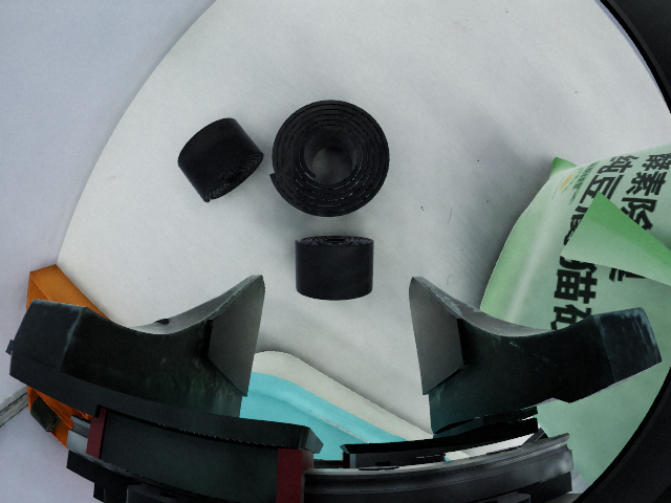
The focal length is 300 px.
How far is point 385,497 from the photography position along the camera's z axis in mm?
28

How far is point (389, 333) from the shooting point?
0.968 ft

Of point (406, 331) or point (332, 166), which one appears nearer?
point (332, 166)

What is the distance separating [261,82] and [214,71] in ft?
0.183

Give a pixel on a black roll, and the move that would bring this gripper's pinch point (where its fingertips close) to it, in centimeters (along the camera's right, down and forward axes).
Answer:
[346, 271], offset (0.8, 0.4, 7.5)

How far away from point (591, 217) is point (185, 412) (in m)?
0.112

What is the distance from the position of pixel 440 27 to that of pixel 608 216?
0.287 meters

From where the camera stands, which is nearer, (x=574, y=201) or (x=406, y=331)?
(x=574, y=201)

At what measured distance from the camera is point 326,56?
9.77 inches

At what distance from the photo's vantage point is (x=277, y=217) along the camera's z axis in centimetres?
27.6

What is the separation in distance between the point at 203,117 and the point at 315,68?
0.121 meters

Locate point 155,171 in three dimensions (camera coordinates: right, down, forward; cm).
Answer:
(-19.0, -8.5, 26.9)

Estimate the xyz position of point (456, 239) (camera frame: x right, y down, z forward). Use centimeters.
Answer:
(11.9, -1.2, 27.8)

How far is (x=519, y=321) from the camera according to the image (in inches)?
6.45

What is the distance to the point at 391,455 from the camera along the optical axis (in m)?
0.066

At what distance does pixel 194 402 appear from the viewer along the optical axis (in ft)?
0.248

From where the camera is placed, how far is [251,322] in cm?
13.2

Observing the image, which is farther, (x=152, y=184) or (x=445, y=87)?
(x=152, y=184)
